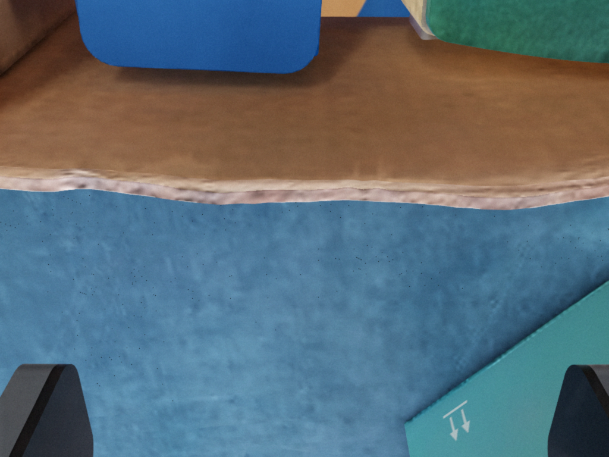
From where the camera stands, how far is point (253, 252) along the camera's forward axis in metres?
0.34

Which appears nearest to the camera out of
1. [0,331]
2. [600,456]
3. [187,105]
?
[600,456]

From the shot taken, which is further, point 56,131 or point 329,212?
point 329,212

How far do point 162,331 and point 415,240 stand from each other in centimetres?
15.0

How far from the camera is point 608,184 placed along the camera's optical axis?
14.3 cm

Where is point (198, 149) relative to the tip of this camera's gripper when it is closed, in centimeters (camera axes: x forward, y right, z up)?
(5.3, -2.7, 4.5)

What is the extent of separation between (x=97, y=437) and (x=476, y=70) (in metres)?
0.33

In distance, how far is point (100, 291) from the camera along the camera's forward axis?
351 mm

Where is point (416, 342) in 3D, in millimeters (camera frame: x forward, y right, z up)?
(375, 65, -66)

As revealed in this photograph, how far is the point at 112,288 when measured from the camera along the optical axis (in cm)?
35.1

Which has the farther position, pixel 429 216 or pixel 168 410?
pixel 168 410

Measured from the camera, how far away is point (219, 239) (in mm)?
336

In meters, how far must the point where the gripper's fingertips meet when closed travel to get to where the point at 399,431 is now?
0.33

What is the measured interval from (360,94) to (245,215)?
157 millimetres

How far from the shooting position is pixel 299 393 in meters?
0.39

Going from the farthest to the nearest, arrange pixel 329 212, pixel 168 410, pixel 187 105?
pixel 168 410, pixel 329 212, pixel 187 105

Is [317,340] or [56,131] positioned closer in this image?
[56,131]

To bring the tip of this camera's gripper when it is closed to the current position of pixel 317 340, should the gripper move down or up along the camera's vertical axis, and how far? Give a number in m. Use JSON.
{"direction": "down", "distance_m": 0.037}

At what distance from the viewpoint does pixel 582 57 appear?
0.592 feet

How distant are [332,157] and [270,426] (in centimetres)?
29.4

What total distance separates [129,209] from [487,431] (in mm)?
225

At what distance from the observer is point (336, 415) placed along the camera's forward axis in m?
0.40

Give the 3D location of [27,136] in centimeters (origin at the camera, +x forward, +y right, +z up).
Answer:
(15.3, -6.5, 2.2)

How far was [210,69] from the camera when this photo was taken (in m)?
0.17

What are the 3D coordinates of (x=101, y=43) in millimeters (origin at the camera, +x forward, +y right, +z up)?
(170, -53, 49)

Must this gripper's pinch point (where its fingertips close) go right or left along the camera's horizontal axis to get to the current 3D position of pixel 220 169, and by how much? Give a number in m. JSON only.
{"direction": "left", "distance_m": 0.021}

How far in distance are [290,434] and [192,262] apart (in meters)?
0.14
